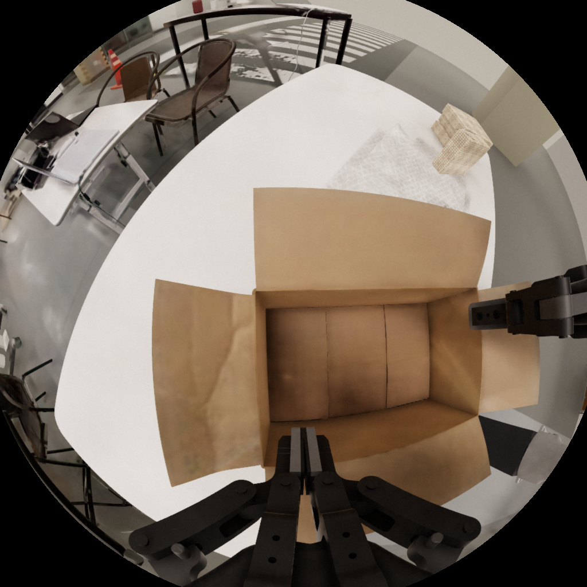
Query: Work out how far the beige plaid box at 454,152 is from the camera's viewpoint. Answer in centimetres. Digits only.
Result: 25.2
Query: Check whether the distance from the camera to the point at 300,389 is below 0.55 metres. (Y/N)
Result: Y
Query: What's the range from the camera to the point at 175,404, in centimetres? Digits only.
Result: 10.1
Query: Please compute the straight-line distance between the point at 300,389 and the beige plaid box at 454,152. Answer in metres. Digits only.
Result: 0.457
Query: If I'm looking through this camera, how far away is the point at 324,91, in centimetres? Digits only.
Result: 35.2
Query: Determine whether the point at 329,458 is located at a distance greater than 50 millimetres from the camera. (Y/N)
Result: Y
